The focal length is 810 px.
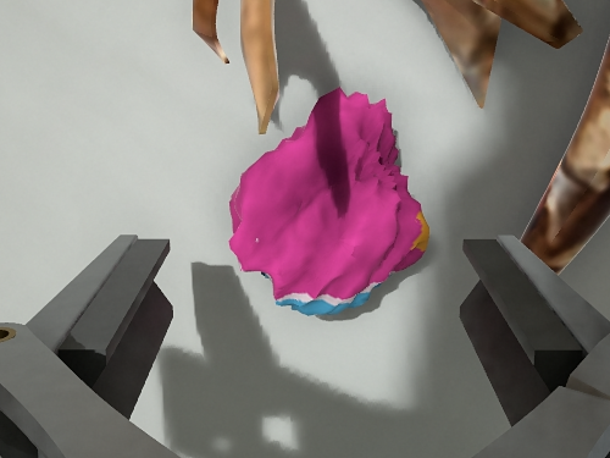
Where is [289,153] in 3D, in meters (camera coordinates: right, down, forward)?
(-0.004, -0.019, 0.198)

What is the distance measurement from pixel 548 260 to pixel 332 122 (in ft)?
0.236

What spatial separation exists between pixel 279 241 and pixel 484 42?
73 millimetres

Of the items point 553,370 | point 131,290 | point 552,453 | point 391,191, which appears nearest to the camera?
point 552,453

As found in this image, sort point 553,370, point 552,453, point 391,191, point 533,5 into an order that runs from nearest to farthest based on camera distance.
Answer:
point 552,453, point 553,370, point 533,5, point 391,191

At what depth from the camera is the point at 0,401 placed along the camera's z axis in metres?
0.104

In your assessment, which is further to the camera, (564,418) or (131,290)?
(131,290)

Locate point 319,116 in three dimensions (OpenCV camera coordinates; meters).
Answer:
(0.003, -0.028, 0.199)

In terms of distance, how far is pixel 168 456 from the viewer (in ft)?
0.285

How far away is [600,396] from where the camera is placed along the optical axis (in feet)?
0.330

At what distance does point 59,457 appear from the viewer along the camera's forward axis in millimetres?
89

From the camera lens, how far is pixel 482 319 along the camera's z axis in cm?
17.5

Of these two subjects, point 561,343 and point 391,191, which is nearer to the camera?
point 561,343

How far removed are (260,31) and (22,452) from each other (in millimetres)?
72

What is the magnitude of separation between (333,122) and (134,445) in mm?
122

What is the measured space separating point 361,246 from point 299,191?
0.81 inches

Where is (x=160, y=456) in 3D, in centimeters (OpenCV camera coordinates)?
(-1.5, 2.4, 8.7)

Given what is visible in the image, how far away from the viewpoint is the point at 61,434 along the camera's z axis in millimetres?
91

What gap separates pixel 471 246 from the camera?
180mm

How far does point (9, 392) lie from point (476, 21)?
0.149m

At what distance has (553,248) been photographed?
217mm

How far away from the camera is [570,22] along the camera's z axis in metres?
0.177

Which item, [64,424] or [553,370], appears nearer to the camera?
[64,424]
